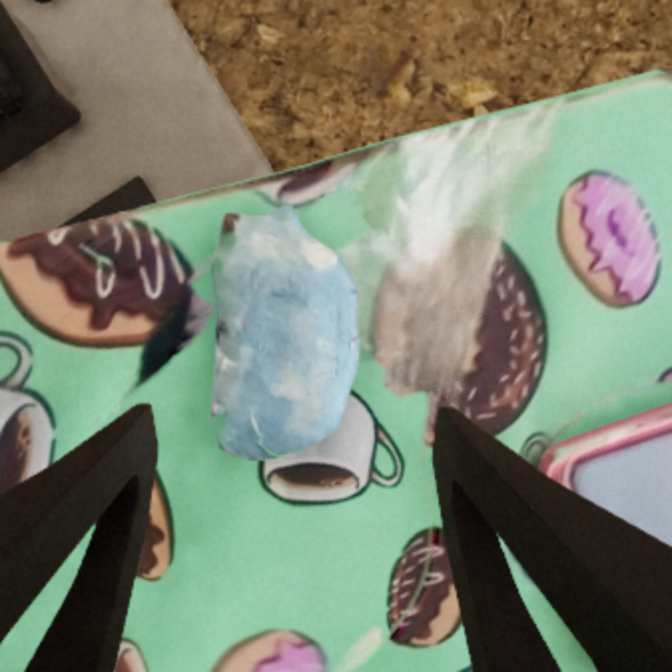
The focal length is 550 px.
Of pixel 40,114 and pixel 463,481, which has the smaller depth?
I'd say pixel 463,481.
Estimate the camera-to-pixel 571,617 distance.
About 6.8 cm.
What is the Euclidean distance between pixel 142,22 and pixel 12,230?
My estimate is 28.8 cm.
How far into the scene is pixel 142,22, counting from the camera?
Roughly 59.9 cm.
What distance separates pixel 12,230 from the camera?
59.8 cm.
